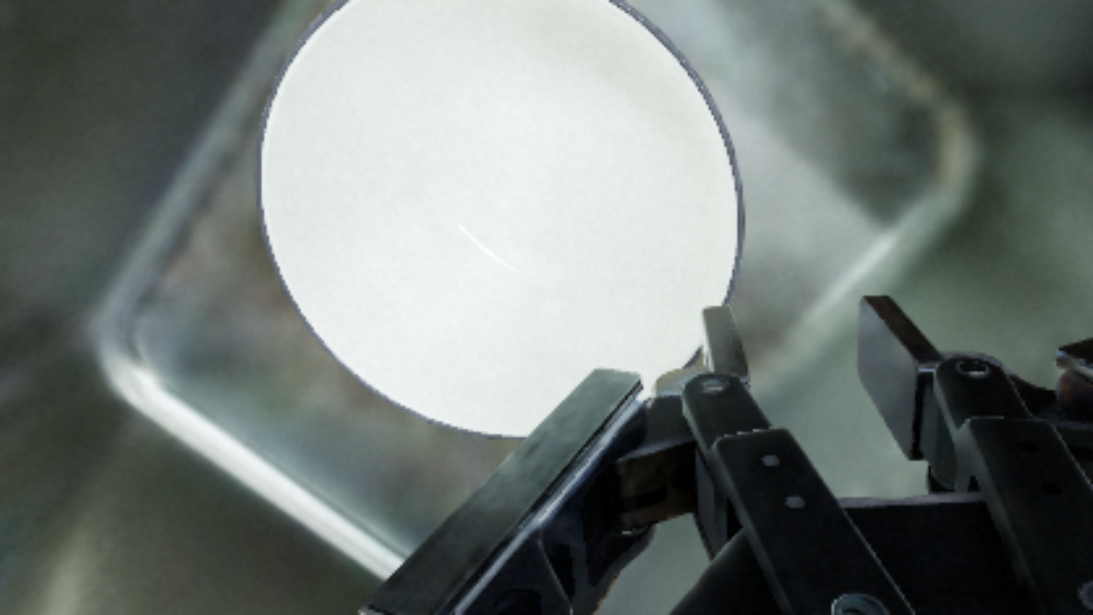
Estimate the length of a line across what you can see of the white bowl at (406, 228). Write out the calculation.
True size: about 15.3 cm
Edge pixels: (269, 255), (726, 129)
Size in the image = sqrt((726 - 269)^2 + (255 - 129)^2) = 474 px
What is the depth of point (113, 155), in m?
0.26
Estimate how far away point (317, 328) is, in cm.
23.5
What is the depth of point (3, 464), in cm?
29.4
